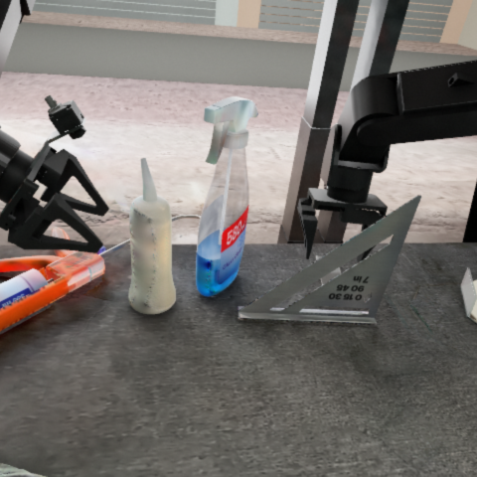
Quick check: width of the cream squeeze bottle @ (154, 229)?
4.9cm

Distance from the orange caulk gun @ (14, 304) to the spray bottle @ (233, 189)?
28.9cm

